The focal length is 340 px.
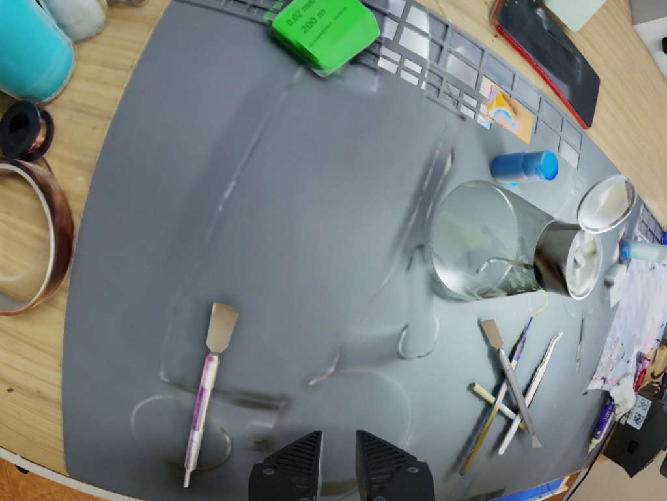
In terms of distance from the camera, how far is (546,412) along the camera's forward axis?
28.1cm

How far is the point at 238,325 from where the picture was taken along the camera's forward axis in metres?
0.179

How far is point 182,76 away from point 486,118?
195 mm

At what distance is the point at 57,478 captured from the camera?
0.598ft

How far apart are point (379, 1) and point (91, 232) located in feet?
0.722

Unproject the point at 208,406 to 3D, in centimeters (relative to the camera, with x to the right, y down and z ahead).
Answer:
(-7.5, 9.3, 17.9)

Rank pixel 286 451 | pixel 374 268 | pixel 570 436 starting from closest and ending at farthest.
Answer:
pixel 286 451
pixel 374 268
pixel 570 436

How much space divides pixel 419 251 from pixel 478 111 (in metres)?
0.107

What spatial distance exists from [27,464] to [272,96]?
368mm

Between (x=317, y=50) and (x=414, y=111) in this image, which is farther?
(x=414, y=111)

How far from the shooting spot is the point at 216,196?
166 mm

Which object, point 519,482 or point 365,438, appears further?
point 519,482

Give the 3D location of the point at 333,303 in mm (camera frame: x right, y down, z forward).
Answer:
(0, 30, 193)

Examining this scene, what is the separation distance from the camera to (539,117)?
8.81 inches

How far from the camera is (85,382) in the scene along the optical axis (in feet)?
0.507

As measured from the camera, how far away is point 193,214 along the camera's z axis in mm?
164

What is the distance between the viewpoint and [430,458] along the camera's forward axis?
237 mm
